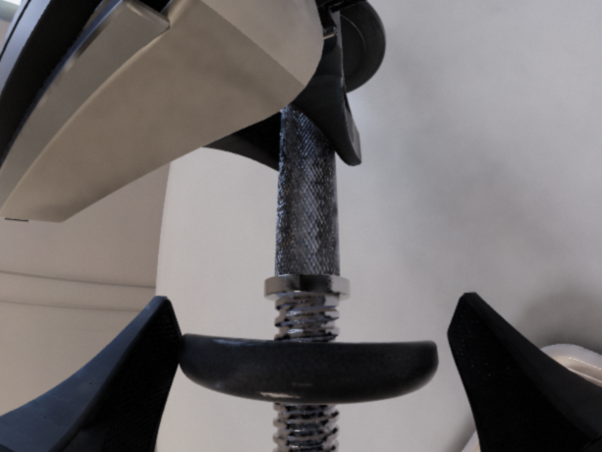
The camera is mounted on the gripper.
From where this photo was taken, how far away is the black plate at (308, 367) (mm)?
roughly 69 millimeters
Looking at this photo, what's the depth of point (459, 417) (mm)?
roughly 153 millimeters
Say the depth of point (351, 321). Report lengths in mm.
roughly 214 millimeters
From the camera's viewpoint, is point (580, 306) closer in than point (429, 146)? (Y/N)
Y
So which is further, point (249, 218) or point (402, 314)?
point (249, 218)
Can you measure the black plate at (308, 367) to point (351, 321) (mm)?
roughly 153 millimeters
